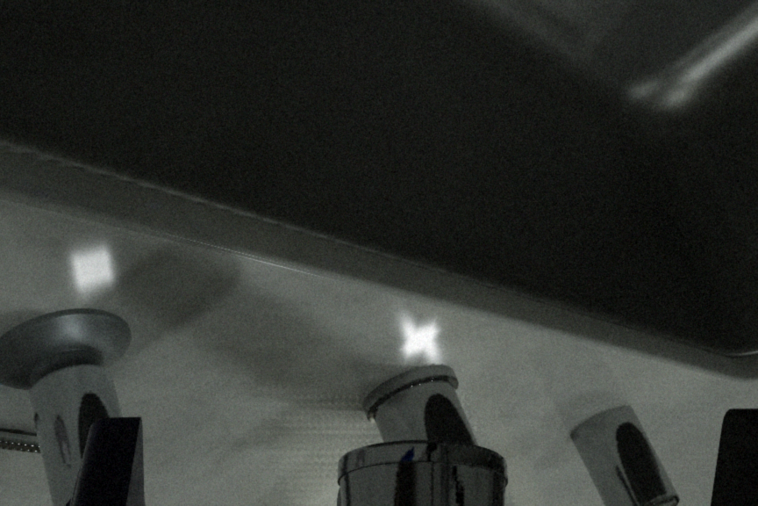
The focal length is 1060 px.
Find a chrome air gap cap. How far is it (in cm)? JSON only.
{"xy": [628, 451], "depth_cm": 64.6}
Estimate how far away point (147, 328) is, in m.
0.390
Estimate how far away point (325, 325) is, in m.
0.436
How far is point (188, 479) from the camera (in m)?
0.524
